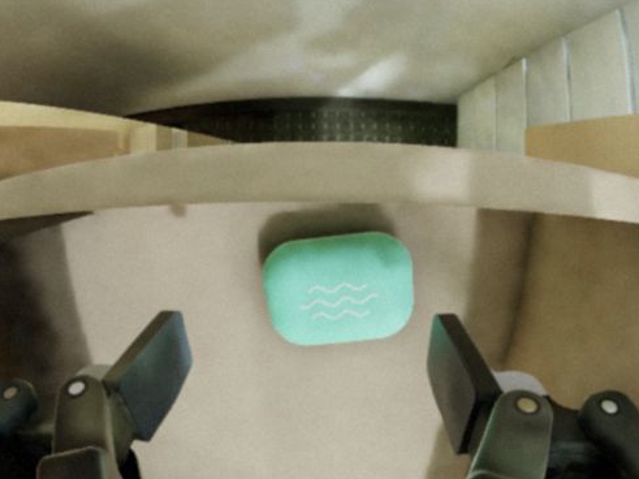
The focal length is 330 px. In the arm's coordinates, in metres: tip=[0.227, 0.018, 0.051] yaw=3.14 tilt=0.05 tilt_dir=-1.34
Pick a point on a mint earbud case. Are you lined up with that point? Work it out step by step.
Mint earbud case: pixel (348, 292)
Where the gripper would land: (311, 303)
Gap right in the image: about 0.013 m
Gap up in the image: about 0.004 m
Image right, in the arm's axes = (cos(yaw), sin(yaw)) = (cos(3.14), sin(3.14)) = (-1.000, 0.002)
Image up, in the arm's axes = (-sin(yaw), cos(yaw)) = (-0.002, -1.000)
Move = gap right * image right + gap up * image up = 0.013 * (-1.000, 0.002) + 0.004 * (-0.002, -1.000) = (-0.013, -0.004) m
New position = tip + move = (0.227, 0.018) + (-0.013, -0.004) = (0.214, 0.014) m
Length of the move = sqrt((-0.013)^2 + (-0.004)^2) = 0.014 m
Lined up (within 0.02 m)? 0.014 < 0.02, so yes
